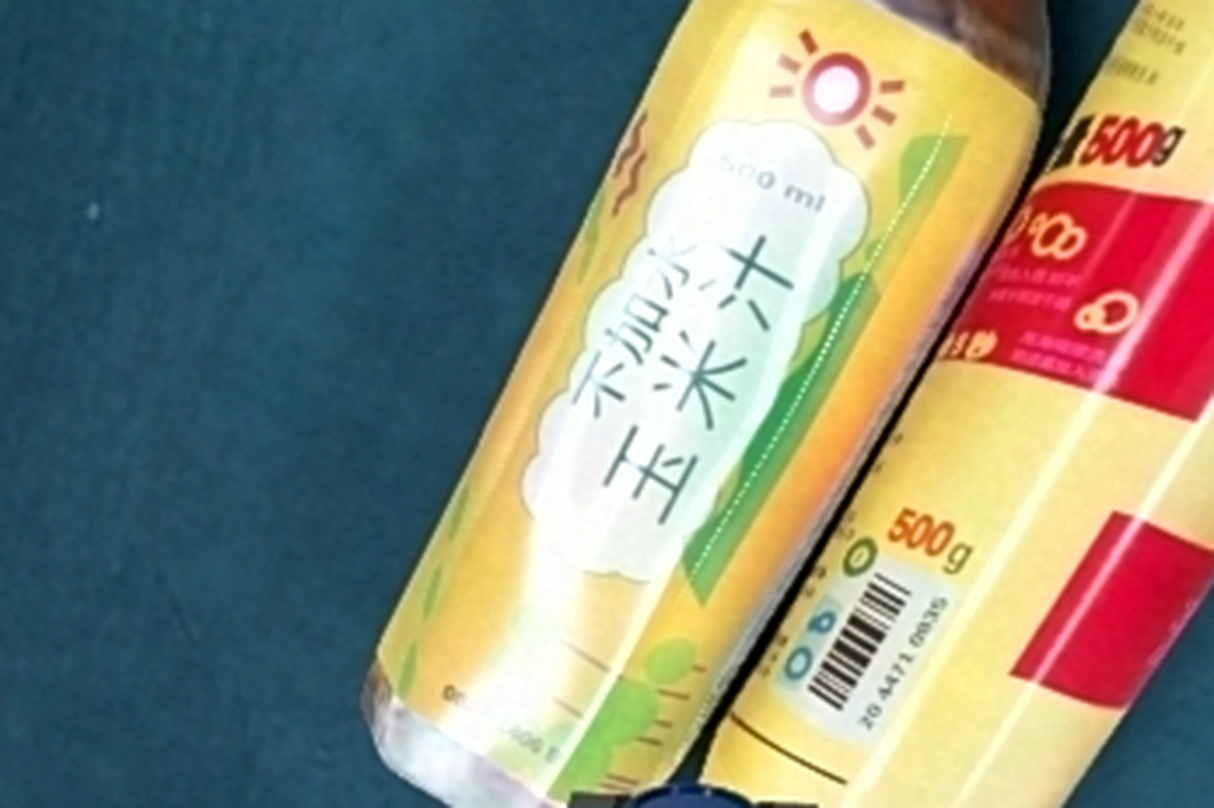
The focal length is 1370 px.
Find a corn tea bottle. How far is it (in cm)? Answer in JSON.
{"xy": [907, 61], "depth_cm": 20.3}
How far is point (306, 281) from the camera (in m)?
0.30
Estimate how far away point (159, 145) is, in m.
0.30
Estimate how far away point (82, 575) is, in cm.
32.9
